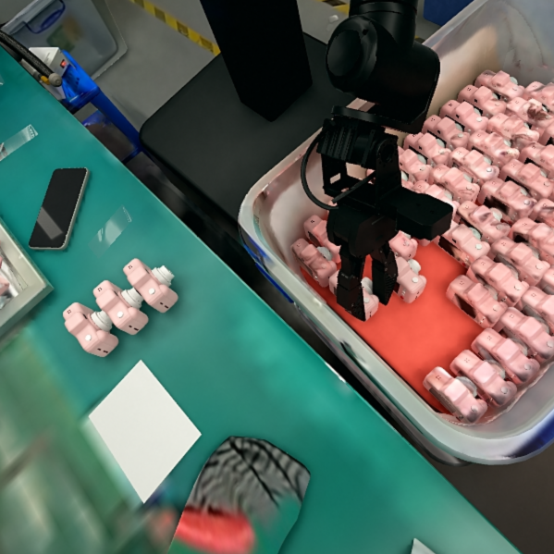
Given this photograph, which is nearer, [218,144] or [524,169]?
[524,169]

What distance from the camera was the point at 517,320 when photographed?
2.031 ft

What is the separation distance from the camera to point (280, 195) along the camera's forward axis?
2.217 feet

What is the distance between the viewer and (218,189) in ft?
4.10

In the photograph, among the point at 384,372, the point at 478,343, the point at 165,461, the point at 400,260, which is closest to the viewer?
the point at 384,372

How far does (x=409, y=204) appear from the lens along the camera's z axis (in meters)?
0.51

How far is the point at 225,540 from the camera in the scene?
51.9cm

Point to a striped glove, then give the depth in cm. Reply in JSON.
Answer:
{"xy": [261, 482], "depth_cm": 53.4}

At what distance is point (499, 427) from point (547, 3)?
0.65 meters

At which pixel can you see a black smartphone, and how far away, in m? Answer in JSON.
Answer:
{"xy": [56, 208], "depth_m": 0.772}

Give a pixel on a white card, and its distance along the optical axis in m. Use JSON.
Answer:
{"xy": [129, 433], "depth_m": 0.605}

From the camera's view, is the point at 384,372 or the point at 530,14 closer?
the point at 384,372

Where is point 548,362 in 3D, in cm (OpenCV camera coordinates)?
(37.0, 11.5, 61.2)

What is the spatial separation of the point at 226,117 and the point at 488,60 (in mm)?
765

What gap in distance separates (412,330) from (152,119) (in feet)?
3.62

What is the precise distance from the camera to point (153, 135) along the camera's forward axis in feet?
4.53

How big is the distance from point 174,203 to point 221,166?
18.20 inches

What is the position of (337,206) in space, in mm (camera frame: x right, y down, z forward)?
(77, -90, 571)

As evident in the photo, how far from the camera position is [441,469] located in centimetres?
117.1

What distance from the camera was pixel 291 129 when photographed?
4.166 feet
